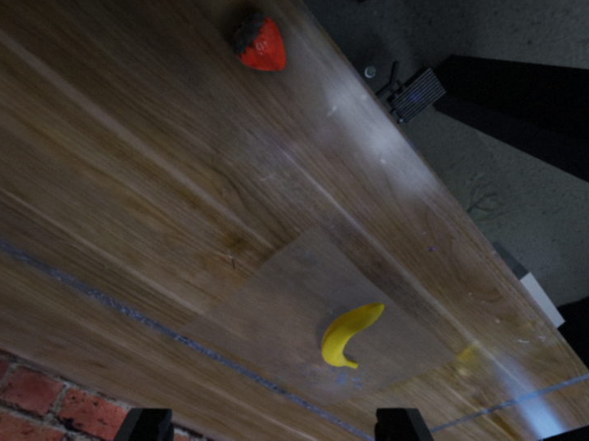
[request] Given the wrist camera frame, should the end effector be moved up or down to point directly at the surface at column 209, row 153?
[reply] Up
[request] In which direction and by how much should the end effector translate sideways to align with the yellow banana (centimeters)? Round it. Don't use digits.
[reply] Right: ten centimetres
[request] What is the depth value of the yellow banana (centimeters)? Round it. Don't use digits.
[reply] Forty-five centimetres
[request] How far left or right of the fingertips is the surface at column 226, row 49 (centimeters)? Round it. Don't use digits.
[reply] Left: five centimetres
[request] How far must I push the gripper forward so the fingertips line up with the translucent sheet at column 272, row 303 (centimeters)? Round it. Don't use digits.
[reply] Thirty-one centimetres
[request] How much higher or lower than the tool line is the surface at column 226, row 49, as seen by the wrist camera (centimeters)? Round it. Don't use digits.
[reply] Up: nineteen centimetres
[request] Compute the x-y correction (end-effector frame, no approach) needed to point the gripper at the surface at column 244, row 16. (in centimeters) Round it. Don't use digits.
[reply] Left: three centimetres, up: twenty-one centimetres
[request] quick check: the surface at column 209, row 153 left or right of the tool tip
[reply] Left
